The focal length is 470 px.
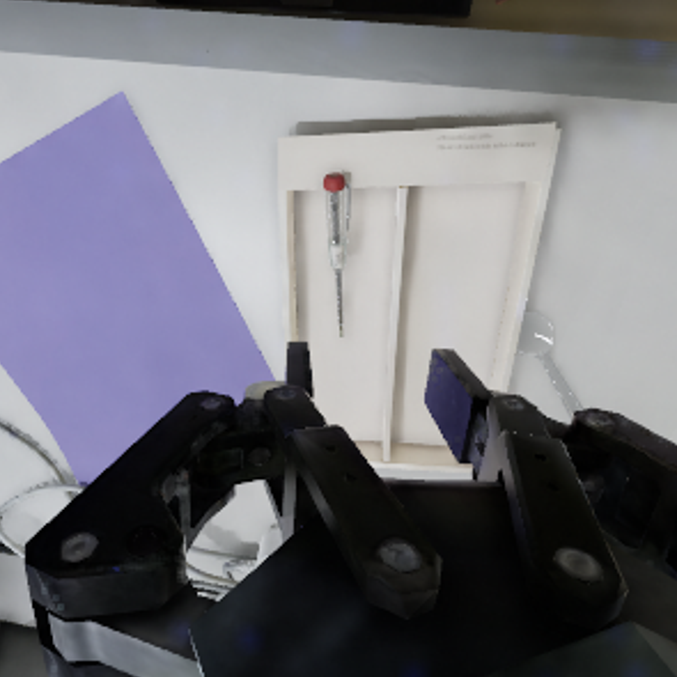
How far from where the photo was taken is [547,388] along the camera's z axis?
1.434ft

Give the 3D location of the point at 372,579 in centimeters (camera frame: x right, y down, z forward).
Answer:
(0.3, 3.3, 6.6)

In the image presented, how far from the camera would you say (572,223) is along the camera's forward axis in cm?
37.8

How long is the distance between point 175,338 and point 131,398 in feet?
0.29

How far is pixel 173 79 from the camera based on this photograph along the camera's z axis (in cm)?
33.3

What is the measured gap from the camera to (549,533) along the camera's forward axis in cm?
7.8

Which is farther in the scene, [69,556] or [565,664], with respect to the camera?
[69,556]

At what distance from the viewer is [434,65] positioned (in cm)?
33.5

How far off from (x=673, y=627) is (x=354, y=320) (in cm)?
34.3

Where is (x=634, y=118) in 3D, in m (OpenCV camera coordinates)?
(0.187, -0.146, 0.349)

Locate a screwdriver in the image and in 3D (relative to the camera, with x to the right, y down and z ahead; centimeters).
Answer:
(333, 189), at (-1.0, -10.1, 32.5)

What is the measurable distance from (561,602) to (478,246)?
0.34 meters

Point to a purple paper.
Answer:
(42,290)

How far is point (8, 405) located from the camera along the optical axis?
17.99 inches

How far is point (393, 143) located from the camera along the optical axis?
12.87 inches

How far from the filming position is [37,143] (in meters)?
0.35

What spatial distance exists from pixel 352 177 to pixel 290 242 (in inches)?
2.65
